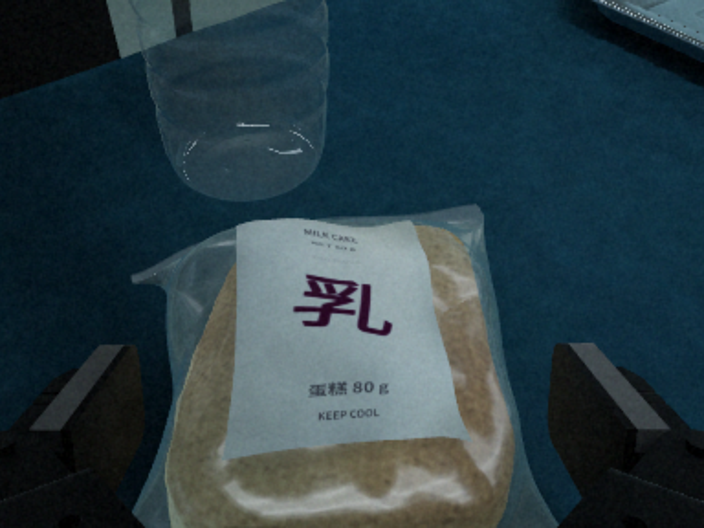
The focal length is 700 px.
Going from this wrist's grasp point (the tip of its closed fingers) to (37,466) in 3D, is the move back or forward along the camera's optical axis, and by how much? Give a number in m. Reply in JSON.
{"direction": "back", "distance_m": 0.057}

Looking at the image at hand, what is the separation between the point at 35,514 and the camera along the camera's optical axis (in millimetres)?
77

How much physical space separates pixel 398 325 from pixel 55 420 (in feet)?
0.25

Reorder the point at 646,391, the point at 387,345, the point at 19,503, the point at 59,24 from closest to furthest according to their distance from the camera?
the point at 19,503 → the point at 646,391 → the point at 387,345 → the point at 59,24

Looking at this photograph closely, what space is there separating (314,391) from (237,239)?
0.168ft

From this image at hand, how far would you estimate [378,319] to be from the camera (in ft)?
0.52

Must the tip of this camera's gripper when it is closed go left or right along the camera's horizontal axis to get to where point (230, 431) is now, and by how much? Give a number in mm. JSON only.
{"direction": "left", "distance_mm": 23}

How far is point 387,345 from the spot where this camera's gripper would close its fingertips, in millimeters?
11

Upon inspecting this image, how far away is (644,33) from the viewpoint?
1.171 feet

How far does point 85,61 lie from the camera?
51.0 centimetres

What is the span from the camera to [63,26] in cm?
48.8

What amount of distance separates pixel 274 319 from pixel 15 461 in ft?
0.23

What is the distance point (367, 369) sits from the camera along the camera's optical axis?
0.483 feet

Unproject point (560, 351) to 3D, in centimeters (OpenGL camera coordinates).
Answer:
(4.1, -1.7, -14.0)

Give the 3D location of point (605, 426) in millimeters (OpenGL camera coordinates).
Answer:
(42, -27, -117)

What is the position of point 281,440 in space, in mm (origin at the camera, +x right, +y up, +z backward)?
(-14, -35, -138)

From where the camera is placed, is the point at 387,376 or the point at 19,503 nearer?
the point at 19,503

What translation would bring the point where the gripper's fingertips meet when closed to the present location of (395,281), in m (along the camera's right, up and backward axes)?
(0.012, 0.020, -0.017)

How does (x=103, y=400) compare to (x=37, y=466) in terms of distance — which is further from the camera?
(x=103, y=400)

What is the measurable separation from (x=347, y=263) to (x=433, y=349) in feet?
0.11

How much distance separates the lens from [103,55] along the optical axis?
515 millimetres

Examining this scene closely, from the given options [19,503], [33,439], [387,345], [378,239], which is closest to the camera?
[19,503]

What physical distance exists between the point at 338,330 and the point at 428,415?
27 millimetres

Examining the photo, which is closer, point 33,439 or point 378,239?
point 33,439

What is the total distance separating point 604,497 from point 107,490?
0.06 meters

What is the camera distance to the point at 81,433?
11.1cm

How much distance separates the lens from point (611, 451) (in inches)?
4.50
